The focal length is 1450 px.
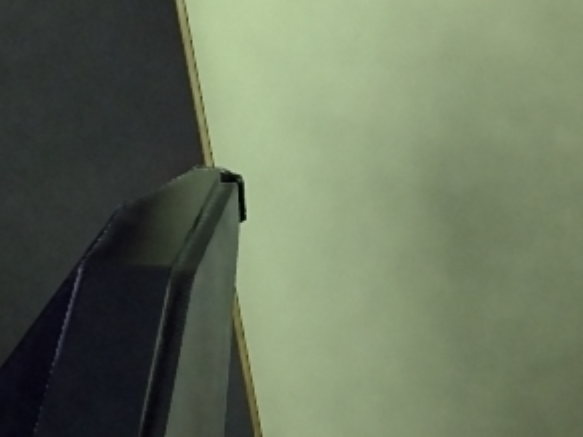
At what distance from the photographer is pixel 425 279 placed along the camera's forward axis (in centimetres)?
20.3

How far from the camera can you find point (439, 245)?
0.657ft

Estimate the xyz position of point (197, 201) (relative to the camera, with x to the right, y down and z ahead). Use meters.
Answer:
(-0.007, -0.001, 0.112)

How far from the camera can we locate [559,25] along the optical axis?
7.36 inches

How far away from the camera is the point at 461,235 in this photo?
200 millimetres

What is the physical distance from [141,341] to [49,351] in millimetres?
10

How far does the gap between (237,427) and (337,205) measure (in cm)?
94.0

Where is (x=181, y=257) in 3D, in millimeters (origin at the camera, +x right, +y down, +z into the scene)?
(-8, 3, 99)

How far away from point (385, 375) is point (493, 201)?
3.1 cm

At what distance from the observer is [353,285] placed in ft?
0.667

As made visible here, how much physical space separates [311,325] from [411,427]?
2.3 cm

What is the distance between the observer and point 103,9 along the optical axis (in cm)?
98.9

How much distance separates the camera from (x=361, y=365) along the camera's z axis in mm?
209

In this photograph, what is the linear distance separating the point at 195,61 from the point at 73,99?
0.839m

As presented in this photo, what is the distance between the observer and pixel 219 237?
0.359 feet

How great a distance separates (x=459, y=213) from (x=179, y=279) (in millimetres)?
108

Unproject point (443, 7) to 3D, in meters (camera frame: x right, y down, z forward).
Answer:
(0.019, -0.027, 0.187)

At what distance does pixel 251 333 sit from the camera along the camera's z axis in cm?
20.7
